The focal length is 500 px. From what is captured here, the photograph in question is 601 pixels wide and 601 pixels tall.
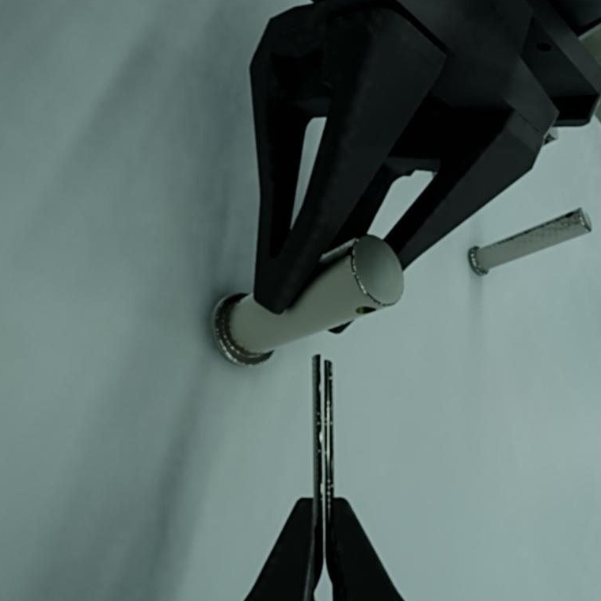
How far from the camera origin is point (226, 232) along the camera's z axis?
0.614 ft

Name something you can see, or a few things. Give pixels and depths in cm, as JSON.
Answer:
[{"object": "large cotter pin", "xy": [316, 414], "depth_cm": 11.2}]

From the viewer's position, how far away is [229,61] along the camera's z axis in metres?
0.215

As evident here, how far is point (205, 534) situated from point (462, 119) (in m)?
0.143

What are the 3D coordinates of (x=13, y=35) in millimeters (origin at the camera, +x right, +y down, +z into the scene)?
(-90, -83, 155)

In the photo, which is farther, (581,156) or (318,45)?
(581,156)

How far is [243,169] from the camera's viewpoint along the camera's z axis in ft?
0.662

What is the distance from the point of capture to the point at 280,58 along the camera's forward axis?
0.145 metres

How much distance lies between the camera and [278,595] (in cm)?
6.7

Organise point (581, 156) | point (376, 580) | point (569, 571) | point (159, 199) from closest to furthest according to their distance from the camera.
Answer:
point (376, 580) → point (159, 199) → point (569, 571) → point (581, 156)

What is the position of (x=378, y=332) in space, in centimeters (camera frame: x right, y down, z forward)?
(3.5, 1.4, 22.7)

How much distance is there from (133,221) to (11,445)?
7.6cm

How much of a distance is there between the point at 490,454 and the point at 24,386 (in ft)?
0.718

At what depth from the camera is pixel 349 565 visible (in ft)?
0.244

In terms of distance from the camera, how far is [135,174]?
0.169m

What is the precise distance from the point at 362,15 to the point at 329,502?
0.105 meters

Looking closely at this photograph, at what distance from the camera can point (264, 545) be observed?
0.160 metres

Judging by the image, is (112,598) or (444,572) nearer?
(112,598)
